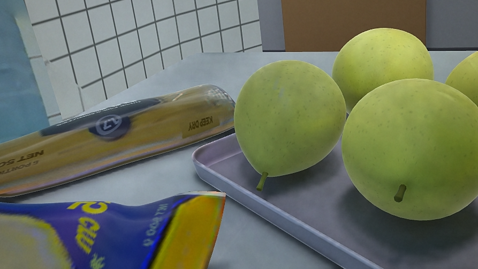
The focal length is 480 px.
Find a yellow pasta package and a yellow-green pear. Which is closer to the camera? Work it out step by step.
Yellow pasta package: at (110, 147), depth ≈ 37.8 cm
Yellow-green pear: at (426, 149), depth ≈ 21.7 cm
Compare the depths: 21.7 < 37.8
Closer to the camera: yellow-green pear
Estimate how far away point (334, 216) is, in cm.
27.7
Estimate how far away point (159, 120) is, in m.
0.40
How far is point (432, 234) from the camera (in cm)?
25.0
